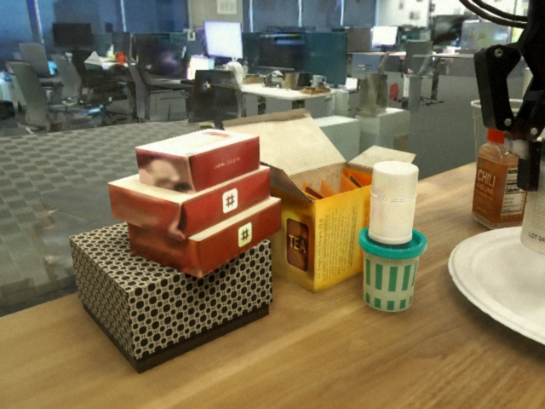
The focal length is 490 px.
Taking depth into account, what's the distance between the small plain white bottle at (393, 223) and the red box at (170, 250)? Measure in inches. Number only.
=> 6.2
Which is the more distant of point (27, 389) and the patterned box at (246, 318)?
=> patterned box at (246, 318)
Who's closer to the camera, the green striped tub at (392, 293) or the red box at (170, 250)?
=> red box
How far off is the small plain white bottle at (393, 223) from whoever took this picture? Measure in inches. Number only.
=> 13.9
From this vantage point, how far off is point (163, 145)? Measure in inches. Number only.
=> 12.5
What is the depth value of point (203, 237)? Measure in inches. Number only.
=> 11.9
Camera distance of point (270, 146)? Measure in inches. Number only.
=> 18.2
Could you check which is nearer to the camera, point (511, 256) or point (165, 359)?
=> point (165, 359)
